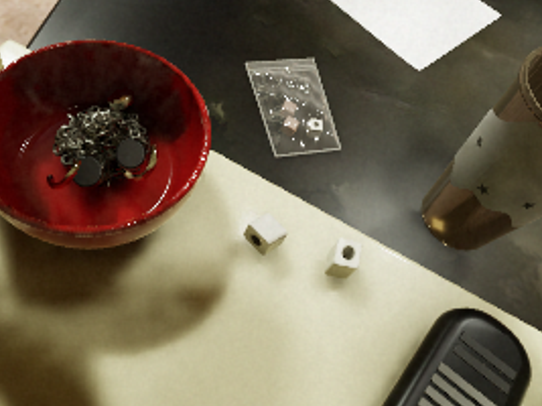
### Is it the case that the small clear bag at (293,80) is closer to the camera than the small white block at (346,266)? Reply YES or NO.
NO

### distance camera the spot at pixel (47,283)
248 millimeters

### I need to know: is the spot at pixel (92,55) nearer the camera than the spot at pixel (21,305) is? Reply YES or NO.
NO

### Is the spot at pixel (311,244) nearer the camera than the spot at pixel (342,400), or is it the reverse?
the spot at pixel (342,400)

